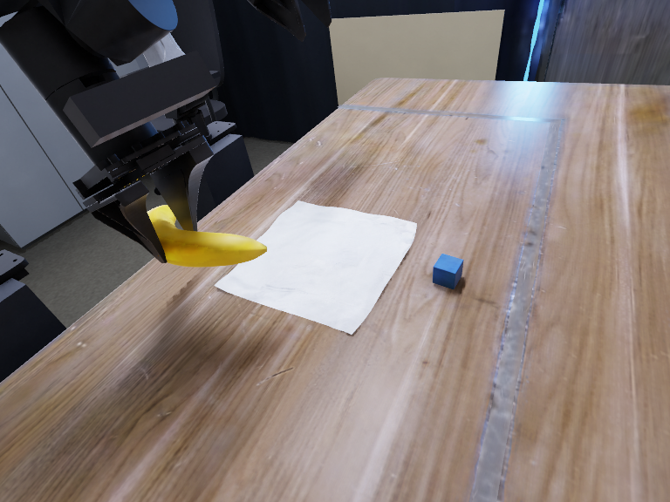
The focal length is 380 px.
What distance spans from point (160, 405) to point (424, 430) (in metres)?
0.25

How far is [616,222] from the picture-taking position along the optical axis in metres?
0.48

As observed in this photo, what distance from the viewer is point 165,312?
457mm

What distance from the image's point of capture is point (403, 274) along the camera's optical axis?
17.93 inches

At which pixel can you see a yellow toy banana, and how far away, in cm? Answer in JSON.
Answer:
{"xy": [189, 255], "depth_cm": 35.8}

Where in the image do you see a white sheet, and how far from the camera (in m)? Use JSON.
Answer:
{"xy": [348, 261], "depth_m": 0.483}

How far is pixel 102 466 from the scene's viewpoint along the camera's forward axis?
1.066 ft

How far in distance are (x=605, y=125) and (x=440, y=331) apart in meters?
0.56

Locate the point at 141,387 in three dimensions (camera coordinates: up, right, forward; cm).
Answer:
(-13.7, -19.4, 38.1)

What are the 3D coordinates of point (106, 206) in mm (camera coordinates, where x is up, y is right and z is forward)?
(38, -198, 329)

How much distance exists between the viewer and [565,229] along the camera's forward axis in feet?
1.57

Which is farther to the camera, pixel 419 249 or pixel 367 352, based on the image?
pixel 419 249

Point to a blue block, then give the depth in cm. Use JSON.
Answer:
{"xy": [453, 267], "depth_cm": 41.7}

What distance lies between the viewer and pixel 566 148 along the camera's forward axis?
63.0 centimetres

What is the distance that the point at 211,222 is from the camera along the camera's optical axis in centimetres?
59.4

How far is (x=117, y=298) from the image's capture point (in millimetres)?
487

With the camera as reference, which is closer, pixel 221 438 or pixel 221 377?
pixel 221 438

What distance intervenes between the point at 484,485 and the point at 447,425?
4.8 centimetres

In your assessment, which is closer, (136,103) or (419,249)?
(136,103)

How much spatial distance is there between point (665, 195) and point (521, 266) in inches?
9.84
